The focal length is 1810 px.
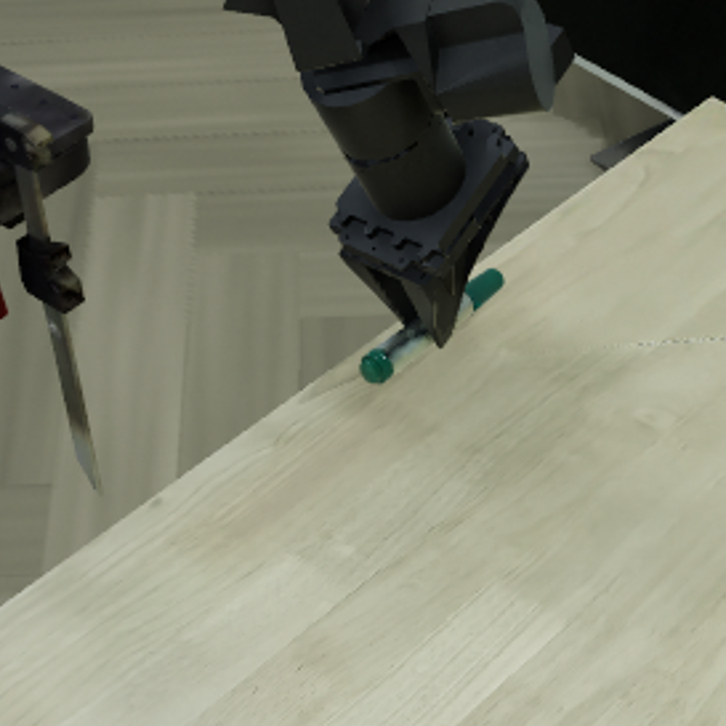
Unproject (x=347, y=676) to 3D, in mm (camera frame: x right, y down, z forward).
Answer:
(-8, 163, 935)

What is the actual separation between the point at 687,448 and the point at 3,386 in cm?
129.3

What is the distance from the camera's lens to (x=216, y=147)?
2577mm

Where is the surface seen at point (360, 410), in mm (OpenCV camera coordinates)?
(-2, 29, 1094)

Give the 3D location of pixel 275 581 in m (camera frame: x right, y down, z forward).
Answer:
(-0.048, 0.120, 0.989)

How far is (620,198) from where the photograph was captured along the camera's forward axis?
1.25 m

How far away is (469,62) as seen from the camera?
2.986 ft

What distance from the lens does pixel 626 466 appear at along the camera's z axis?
1.05 m

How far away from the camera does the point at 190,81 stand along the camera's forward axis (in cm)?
271.4

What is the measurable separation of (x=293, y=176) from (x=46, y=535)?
73.1cm

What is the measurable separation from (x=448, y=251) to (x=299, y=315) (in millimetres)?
1279

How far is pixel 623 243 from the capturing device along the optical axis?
121.4cm

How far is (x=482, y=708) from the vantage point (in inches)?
36.09

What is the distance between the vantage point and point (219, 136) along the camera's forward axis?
102.25 inches

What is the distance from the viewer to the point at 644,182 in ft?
4.16
